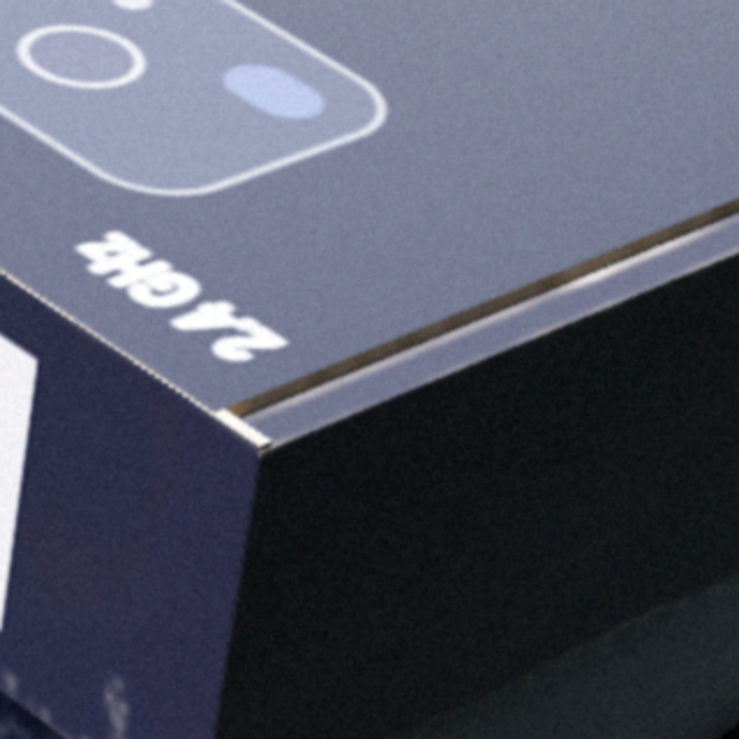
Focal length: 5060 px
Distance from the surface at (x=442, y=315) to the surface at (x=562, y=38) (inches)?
About 2.0 inches
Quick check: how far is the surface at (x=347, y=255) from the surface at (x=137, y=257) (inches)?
About 0.7 inches
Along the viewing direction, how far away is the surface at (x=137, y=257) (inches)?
About 15.3 inches
